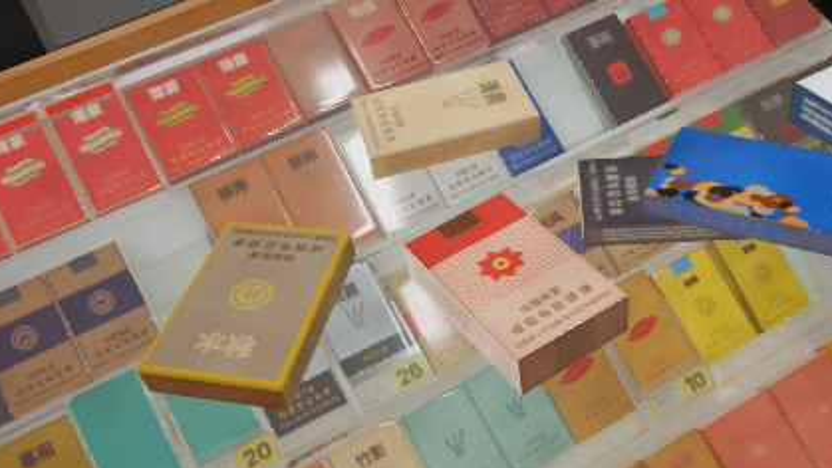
Operator: I'd like the real length of the beige cigarette pack seen at (429, 112), please. Reply in plain English.
Robot: The real-world length of the beige cigarette pack seen at (429, 112) comes to approximately 89 millimetres.
Operator: Now determine: the beige cigarette pack seen at (429, 112) or the gold edged cigarette pack seen at (261, 278), which is farther from the camera? Reply in plain English.
Robot: Between the beige cigarette pack seen at (429, 112) and the gold edged cigarette pack seen at (261, 278), the one lying at greater depth is the beige cigarette pack.
